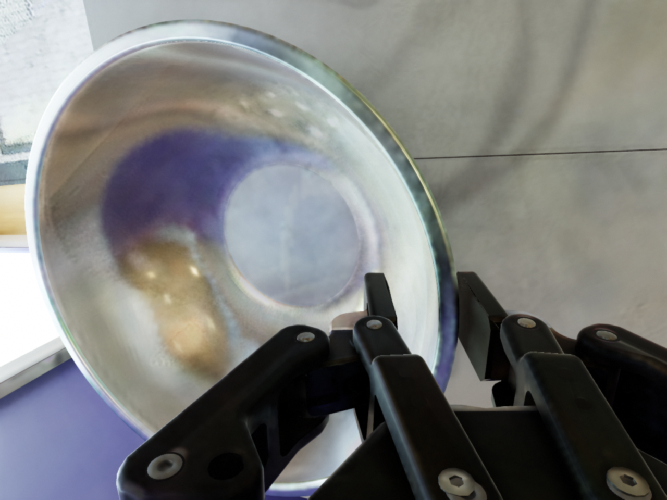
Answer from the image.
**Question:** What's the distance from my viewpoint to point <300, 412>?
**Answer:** Point <300, 412> sits about 12cm away.

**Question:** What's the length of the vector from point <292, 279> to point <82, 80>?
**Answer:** 14cm or so.

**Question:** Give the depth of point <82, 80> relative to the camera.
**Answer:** 17cm.

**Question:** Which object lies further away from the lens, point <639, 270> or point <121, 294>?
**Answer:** Point <121, 294>, I'd say.

